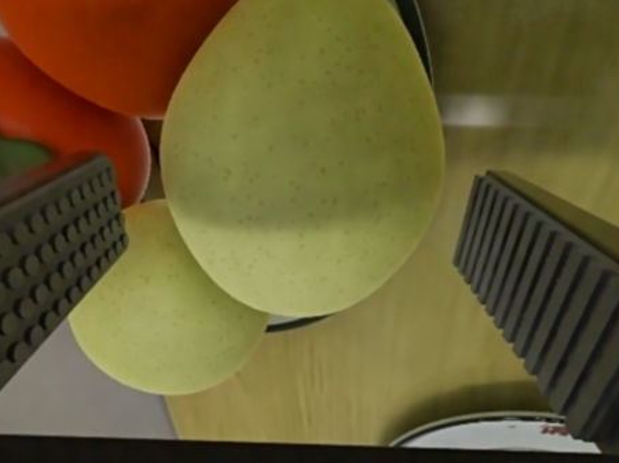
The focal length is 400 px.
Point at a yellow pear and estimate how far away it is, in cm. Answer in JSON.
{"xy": [296, 91], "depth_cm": 7.5}
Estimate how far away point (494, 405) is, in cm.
19.0
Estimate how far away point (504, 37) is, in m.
0.117
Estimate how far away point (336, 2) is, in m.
0.082
